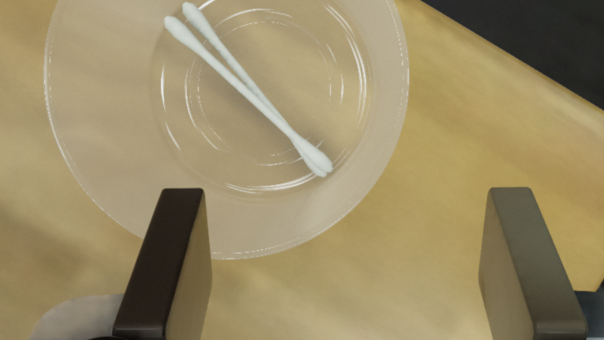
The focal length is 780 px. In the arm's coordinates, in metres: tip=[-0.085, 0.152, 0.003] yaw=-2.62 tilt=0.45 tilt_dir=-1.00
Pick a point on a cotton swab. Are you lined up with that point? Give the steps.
Cotton swab: at (190, 40)
Where the gripper would land: (344, 200)
Offset right in the picture ≈ -0.051 m
Offset up in the picture ≈ 0.046 m
Picture right, in the arm's axes = (cos(yaw), sin(yaw)) = (cos(-2.62), sin(-2.62)) = (-0.867, -0.498)
Picture up, in the arm's axes = (-sin(yaw), cos(yaw)) = (0.498, -0.867)
Move = offset right × picture right + offset up × picture up = -0.051 × (-0.867, -0.498) + 0.046 × (0.498, -0.867) = (0.067, -0.014) m
Target = tip + move = (-0.085, 0.152) + (0.067, -0.014) = (-0.018, 0.138) m
Length of the move = √(0.067² + (-0.014)²) = 0.068 m
Lined up (within 0.02 m)? 0.068 ≥ 0.02, so no
